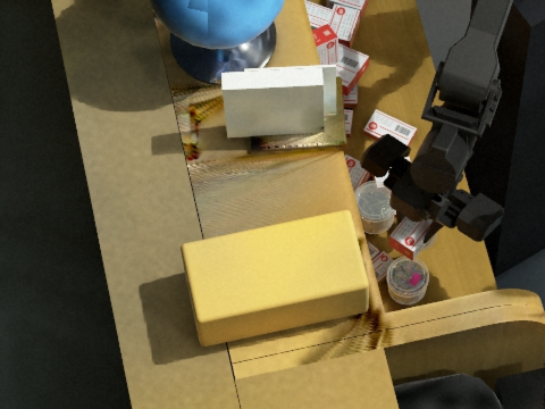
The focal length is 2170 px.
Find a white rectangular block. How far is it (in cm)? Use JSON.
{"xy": [299, 103], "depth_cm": 252.3}
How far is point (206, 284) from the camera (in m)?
2.43
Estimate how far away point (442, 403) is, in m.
2.51
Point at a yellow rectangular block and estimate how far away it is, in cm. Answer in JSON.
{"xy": [251, 274], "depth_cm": 243.6}
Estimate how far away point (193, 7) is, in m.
2.46
